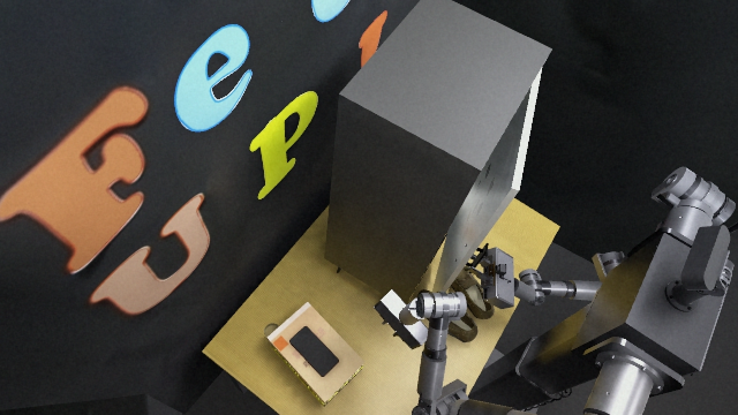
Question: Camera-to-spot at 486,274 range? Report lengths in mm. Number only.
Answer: 1370

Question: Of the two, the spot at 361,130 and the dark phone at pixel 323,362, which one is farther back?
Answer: dark phone at pixel 323,362

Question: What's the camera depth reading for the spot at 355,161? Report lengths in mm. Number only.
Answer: 1163

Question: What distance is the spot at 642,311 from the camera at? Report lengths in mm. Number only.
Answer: 1087

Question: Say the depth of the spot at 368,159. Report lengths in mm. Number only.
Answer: 1128

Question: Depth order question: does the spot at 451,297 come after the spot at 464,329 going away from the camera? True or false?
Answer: false

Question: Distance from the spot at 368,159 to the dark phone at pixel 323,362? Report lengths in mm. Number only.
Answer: 728

